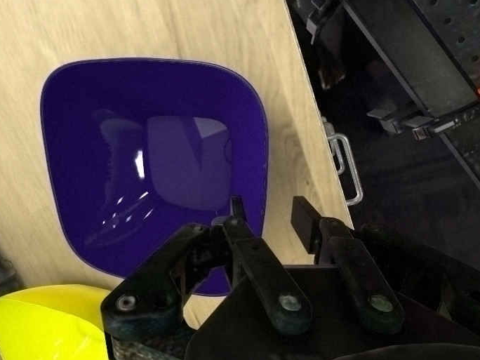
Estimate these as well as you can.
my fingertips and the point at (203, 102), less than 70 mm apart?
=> No.
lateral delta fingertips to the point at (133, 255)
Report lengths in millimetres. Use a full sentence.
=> The lateral move that lines the hand up with the point at (133, 255) is 121 mm left.
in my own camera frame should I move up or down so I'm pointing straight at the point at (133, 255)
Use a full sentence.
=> To be aimed dead at the point at (133, 255), I should move in my camera view down.
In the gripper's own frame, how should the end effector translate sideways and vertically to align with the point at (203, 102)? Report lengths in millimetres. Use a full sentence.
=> To center the point at (203, 102) on the tool axis, the gripper moves 44 mm left and 69 mm up.
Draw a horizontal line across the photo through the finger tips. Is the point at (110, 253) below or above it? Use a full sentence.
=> In the photo, the point at (110, 253) is below the finger tips.
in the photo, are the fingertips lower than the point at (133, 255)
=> No.
